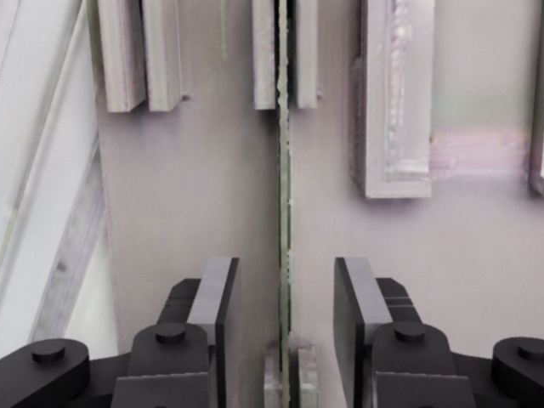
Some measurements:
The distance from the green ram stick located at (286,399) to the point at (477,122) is 9.2 cm.
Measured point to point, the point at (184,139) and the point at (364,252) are 6.2 cm apart.
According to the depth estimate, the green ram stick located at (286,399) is 18.8 cm from the camera.
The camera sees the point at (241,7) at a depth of 18.9 cm.
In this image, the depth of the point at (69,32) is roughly 20.0 cm.
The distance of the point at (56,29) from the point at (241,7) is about 5.3 cm.
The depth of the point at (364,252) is 20.8 cm.
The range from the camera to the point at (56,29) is 19.9 cm.
